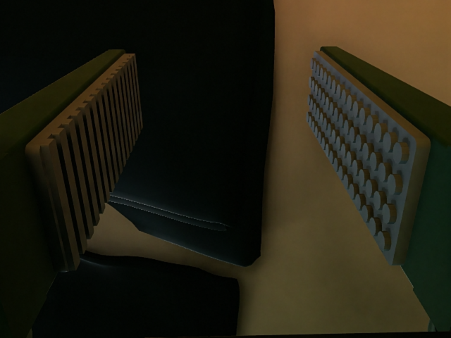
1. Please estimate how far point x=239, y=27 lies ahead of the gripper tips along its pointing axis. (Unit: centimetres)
2.5 centimetres.
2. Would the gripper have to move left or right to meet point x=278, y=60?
Right.
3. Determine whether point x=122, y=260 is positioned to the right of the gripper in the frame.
No.
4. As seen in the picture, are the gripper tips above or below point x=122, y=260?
Above.
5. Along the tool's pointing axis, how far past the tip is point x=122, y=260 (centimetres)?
4.4 centimetres.
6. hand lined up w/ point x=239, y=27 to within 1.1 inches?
Yes.
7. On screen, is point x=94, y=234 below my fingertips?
Yes.
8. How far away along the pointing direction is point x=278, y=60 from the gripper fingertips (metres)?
0.031 metres.
